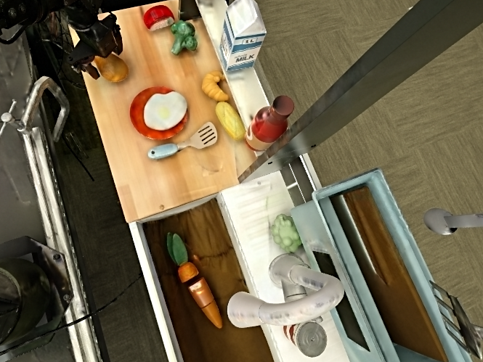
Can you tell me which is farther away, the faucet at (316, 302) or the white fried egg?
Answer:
the white fried egg
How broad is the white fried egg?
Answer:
approximately 7.2 centimetres
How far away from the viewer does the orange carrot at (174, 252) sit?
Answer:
approximately 56.3 centimetres
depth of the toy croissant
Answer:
approximately 52.3 centimetres
